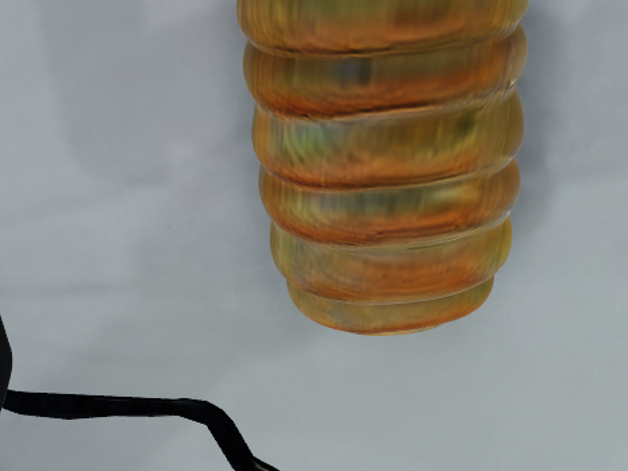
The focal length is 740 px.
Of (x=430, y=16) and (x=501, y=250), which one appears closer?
(x=430, y=16)

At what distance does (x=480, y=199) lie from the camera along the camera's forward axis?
0.578 ft

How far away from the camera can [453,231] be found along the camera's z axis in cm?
17.9

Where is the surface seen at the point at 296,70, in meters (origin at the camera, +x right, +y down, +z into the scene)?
(-0.004, -0.035, 0.157)

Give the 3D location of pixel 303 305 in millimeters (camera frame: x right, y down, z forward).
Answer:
(-3, 20, 206)

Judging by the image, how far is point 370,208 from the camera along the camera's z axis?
174mm

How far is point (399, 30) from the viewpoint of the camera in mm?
146

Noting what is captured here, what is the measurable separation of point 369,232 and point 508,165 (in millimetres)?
39

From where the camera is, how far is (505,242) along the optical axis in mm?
194

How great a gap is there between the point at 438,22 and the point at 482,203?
0.160 ft

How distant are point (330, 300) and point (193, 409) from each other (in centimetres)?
4.7

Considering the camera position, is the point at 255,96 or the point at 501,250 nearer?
the point at 255,96

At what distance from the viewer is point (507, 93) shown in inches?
6.55

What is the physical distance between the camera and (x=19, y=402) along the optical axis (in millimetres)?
195

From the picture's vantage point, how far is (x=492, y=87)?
15.9 centimetres

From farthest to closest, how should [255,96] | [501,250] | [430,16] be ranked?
[501,250]
[255,96]
[430,16]

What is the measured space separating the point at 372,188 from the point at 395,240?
16 millimetres
